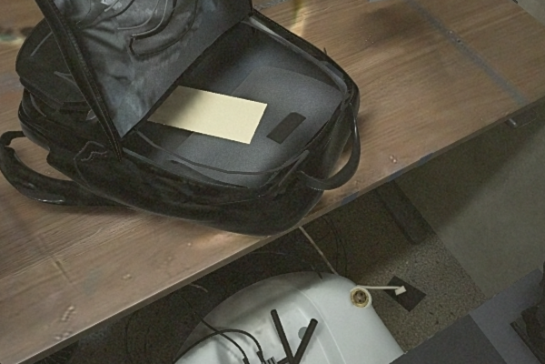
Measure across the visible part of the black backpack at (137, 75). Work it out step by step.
Real size ≈ 46.2 cm
Endpoints: (16, 57), (358, 110)
Apparent size = √((358 − 16)² + (110 − 57)²) = 346 px
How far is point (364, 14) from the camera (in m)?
0.949
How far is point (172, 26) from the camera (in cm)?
59.1
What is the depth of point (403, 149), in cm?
76.3
